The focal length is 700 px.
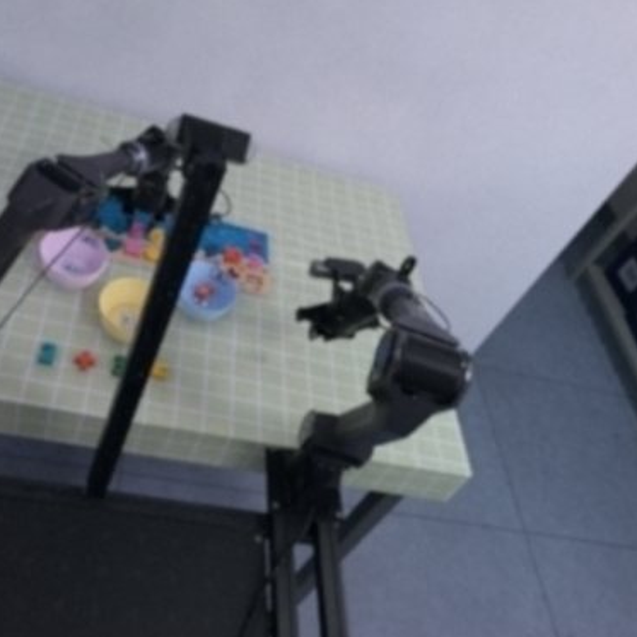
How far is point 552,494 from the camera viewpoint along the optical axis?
2376mm

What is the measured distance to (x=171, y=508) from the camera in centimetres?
108.2

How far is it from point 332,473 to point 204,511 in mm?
207

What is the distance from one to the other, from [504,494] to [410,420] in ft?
5.233

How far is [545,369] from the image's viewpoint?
2.760 meters

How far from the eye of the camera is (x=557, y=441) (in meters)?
2.538

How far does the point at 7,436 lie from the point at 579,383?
2.022 meters

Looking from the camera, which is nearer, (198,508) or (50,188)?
(50,188)

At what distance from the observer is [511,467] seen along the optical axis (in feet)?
7.813

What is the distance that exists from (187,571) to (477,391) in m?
1.685

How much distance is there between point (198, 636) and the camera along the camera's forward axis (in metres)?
0.978

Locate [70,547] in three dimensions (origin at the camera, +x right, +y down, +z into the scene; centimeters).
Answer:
(-34.4, 31.3, 97.6)

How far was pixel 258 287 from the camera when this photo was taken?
53.65 inches

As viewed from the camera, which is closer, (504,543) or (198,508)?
(198,508)

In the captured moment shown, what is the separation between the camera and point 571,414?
104.49 inches

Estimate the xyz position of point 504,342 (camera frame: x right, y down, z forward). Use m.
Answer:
(0.682, 0.079, 2.773)

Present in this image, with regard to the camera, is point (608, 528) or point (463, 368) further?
point (608, 528)
